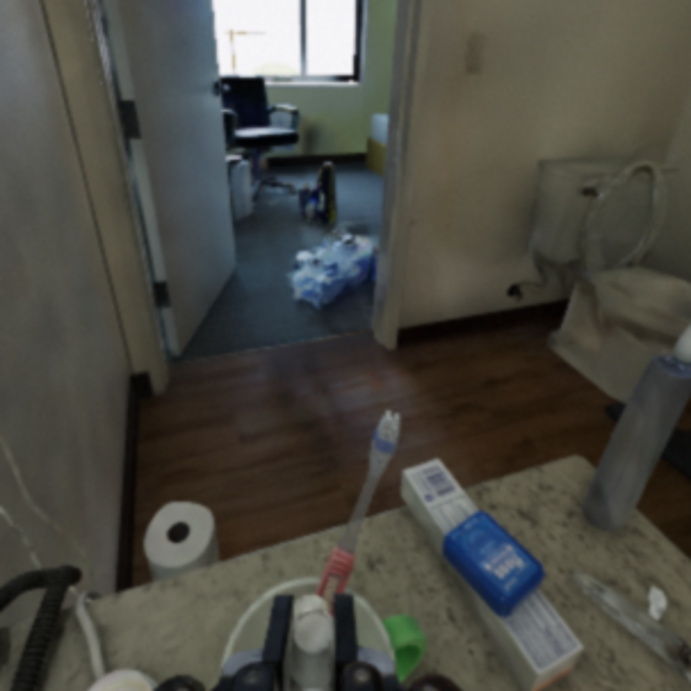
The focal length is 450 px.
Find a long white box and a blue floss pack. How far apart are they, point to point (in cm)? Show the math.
Long white box: at (518, 641), depth ~ 25.6 cm
Blue floss pack: at (516, 573), depth ~ 27.2 cm
Difference across the image ~ 2.9 cm
Depth difference = 27.2 - 25.6 = 1.6 cm
Straight-line distance = sqrt(difference across the image**2 + depth difference**2) = sqrt(2.9**2 + 1.6**2) = 3.3 cm
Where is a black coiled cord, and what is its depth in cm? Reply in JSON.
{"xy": [55, 587], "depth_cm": 28.5}
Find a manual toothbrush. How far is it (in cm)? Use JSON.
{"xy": [327, 591], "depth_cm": 21.9}
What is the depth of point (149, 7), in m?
1.417
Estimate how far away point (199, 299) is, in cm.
201.7
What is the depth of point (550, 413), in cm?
166.8
